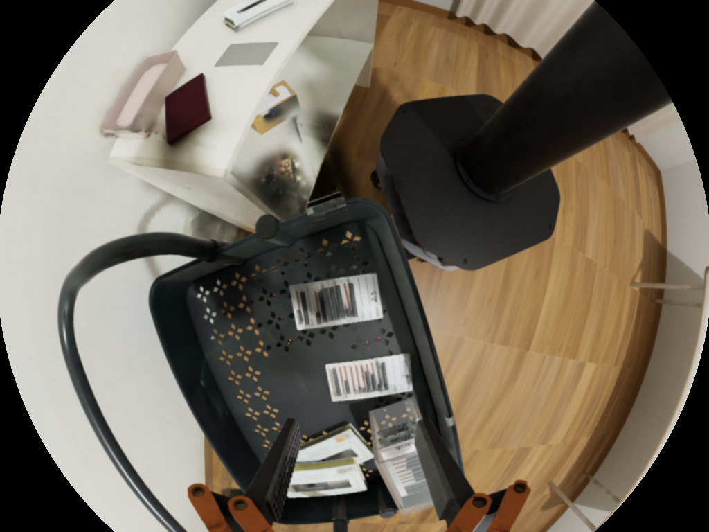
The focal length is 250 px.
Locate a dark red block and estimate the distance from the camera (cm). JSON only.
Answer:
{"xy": [188, 113], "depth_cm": 23.6}

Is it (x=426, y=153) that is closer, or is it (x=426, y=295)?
(x=426, y=153)

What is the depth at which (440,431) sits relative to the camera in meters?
0.266

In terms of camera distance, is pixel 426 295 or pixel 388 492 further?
pixel 426 295

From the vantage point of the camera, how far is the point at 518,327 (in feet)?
3.037

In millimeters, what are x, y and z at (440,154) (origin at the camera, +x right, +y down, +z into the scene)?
(212, -273, 539)

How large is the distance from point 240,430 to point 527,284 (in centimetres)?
116.2

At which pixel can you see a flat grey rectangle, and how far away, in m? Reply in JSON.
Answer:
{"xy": [238, 50], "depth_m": 0.246}

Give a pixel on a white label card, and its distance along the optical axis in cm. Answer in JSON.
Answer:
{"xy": [331, 307], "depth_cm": 26.6}

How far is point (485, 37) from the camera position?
95.6 cm

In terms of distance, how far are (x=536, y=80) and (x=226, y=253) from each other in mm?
469

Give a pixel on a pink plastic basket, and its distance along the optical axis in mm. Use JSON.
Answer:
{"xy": [151, 76], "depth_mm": 215}

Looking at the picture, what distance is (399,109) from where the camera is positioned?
0.542 m

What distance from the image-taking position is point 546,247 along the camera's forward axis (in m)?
0.932

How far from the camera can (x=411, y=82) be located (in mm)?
946

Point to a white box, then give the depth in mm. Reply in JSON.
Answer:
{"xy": [352, 475], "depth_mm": 238}

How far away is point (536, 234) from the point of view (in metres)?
0.536

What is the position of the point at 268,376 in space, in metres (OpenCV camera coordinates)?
(-0.105, 0.135, 0.269)

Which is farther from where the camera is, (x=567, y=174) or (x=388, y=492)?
(x=567, y=174)

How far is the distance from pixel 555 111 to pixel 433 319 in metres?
0.832

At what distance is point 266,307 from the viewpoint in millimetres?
270

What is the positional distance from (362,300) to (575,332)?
55.09 inches

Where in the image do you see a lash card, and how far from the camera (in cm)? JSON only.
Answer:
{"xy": [348, 386], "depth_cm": 26.7}
